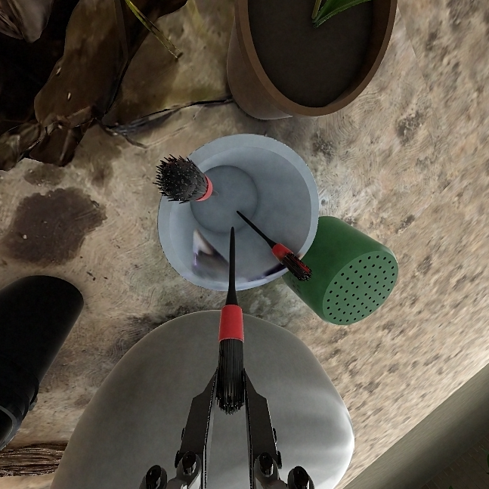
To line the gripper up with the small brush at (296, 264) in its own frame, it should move 9.0 cm to the right and 6.1 cm up.
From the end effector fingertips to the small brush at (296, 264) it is 15.3 cm.
